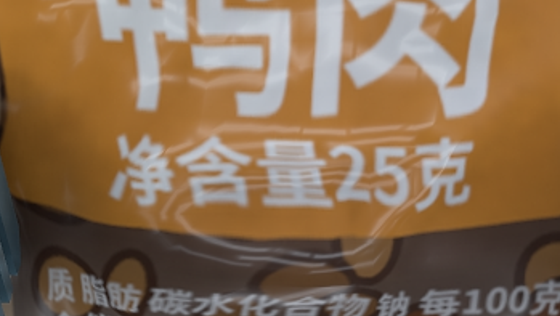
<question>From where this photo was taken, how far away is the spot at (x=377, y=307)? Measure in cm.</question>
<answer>10.8 cm</answer>
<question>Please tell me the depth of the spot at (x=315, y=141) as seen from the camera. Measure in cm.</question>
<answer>9.9 cm</answer>
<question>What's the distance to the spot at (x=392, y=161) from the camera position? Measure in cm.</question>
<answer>9.9 cm</answer>
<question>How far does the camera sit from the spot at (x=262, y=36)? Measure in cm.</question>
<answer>9.7 cm</answer>
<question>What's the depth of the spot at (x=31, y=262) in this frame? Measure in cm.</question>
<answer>11.5 cm</answer>
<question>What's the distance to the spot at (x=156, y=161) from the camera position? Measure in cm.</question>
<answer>10.0 cm</answer>
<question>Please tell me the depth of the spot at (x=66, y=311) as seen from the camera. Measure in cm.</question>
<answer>11.7 cm</answer>
